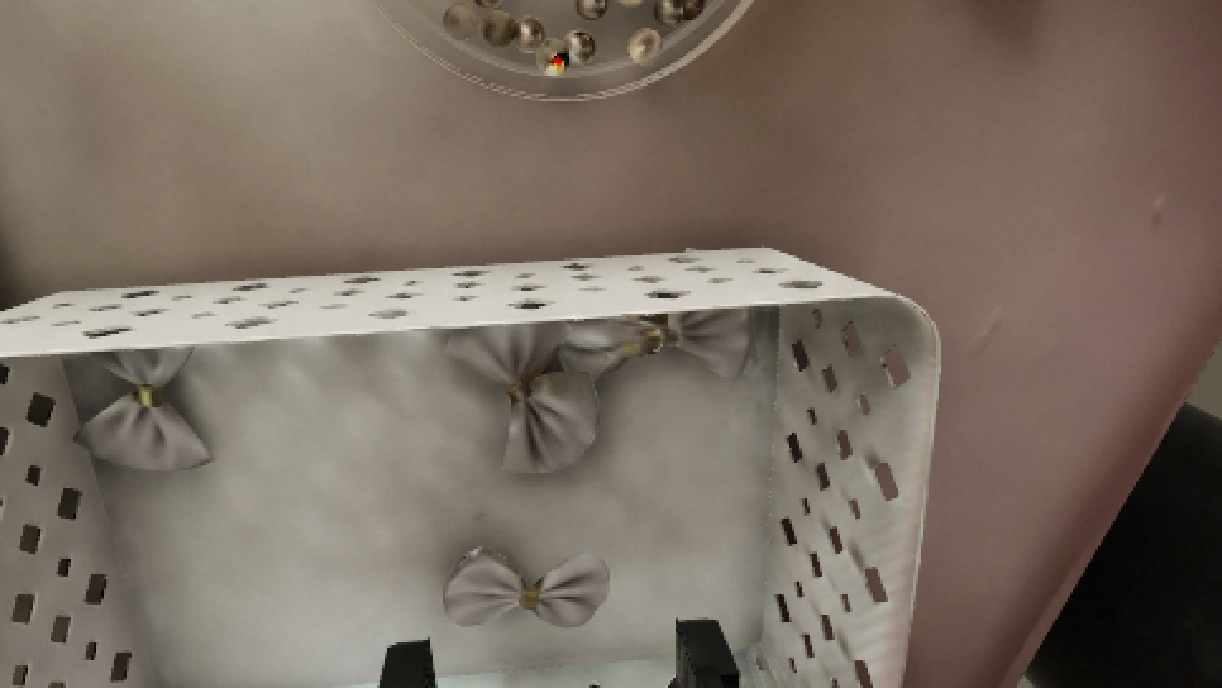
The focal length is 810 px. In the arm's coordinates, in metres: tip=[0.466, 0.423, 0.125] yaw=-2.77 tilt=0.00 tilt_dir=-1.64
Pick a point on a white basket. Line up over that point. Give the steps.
White basket: pixel (335, 534)
Spot straight below the gripper: (544, 542)
Error right in the image: about -0.054 m
Error up in the image: about 0.008 m
Image right, in the arm's axes = (cos(yaw), sin(yaw)) = (cos(-2.77), sin(-2.77)) = (-0.932, -0.363)
Image up, in the arm's axes = (-sin(yaw), cos(yaw)) = (0.363, -0.932)
Move = error right * image right + error up * image up = -0.054 * (-0.932, -0.363) + 0.008 * (0.363, -0.932) = (0.053, 0.012) m
Target = tip + move = (0.466, 0.423) + (0.053, 0.012) = (0.519, 0.435) m
Length of the move = sqrt(0.053^2 + 0.012^2) = 0.054 m
Lined up already (within 0.02 m)? 0.054 >= 0.02, so no
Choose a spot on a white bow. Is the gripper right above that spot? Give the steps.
White bow: pixel (107, 436)
Spot straight below the gripper: (544, 542)
Error right in the image: about -0.100 m
Error up in the image: about 0.042 m
Image right, in the arm's axes = (cos(yaw), sin(yaw)) = (cos(-2.77), sin(-2.77)) = (-0.932, -0.363)
Image up, in the arm's axes = (-sin(yaw), cos(yaw)) = (0.363, -0.932)
Move = error right * image right + error up * image up = -0.100 * (-0.932, -0.363) + 0.042 * (0.363, -0.932) = (0.108, -0.003) m
Target = tip + move = (0.466, 0.423) + (0.108, -0.003) = (0.574, 0.420) m
Length of the move = sqrt(0.108^2 + (-0.003)^2) = 0.108 m
Lined up (within 0.02 m)? 0.108 >= 0.02, so no
